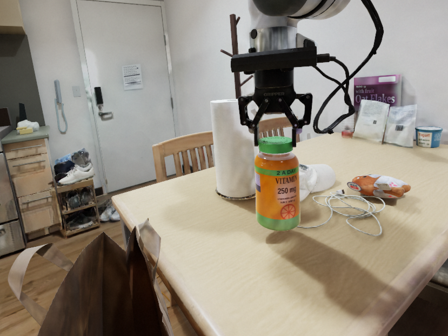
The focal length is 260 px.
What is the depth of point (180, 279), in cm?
46.5
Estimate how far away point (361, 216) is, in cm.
60.7
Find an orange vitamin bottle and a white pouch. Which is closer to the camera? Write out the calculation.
Orange vitamin bottle: at (277, 179), depth: about 49.9 cm
White pouch: at (378, 114), depth: about 121.5 cm
Comparison: 49.9 < 121.5
Answer: orange vitamin bottle
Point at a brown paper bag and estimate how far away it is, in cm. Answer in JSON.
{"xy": [105, 322], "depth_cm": 57.1}
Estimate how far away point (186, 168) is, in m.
1.254
